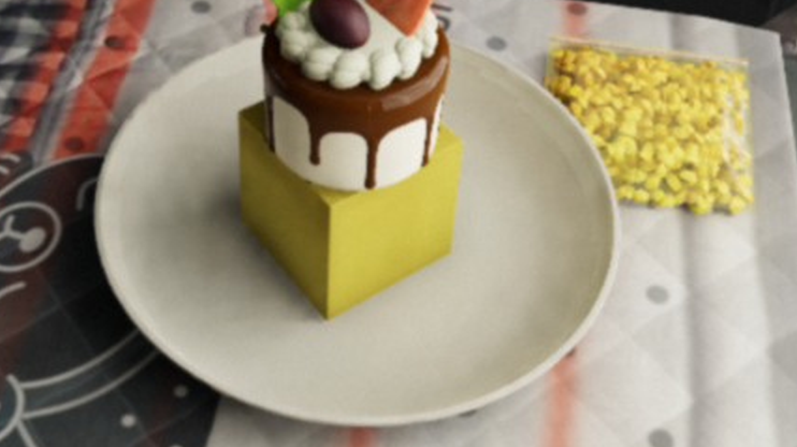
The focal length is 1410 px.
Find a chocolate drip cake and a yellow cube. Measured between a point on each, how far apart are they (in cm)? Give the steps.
Chocolate drip cake: at (345, 57), depth ≈ 45.3 cm
Yellow cube: at (309, 247), depth ≈ 50.3 cm
Difference across the image ≈ 6.9 cm
Depth difference = 50.3 - 45.3 = 5.0 cm
Total distance = √(difference across the image² + depth difference²) = √(6.9² + 5.0²) = 8.5 cm
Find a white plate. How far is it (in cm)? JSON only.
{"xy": [186, 302], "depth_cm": 51.9}
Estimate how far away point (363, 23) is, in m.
0.454
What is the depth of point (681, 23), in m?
0.638
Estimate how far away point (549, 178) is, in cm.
55.3
